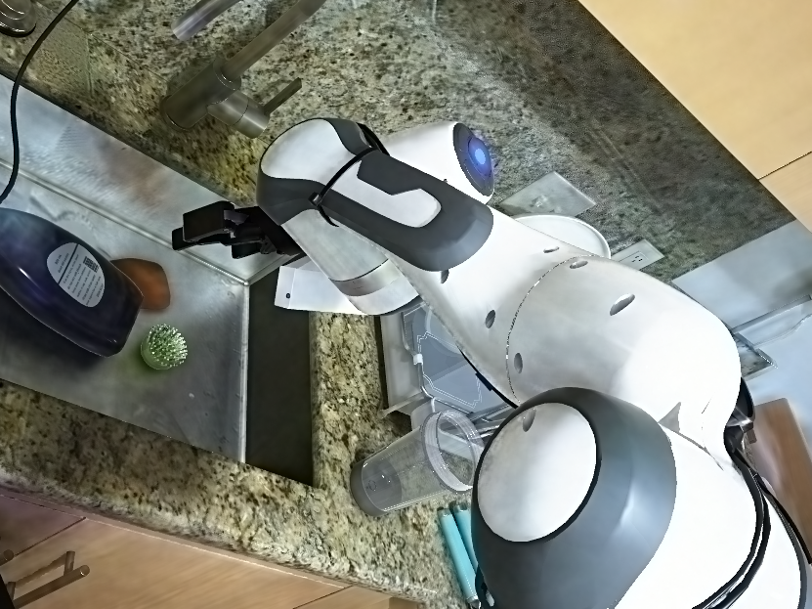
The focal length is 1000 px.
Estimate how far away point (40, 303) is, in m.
1.18
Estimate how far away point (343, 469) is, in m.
1.28
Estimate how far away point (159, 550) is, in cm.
117.7
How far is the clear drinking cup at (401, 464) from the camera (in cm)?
126.6
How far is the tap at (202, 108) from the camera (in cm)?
136.1
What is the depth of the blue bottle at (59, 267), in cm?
121.1
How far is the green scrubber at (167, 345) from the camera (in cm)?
137.0
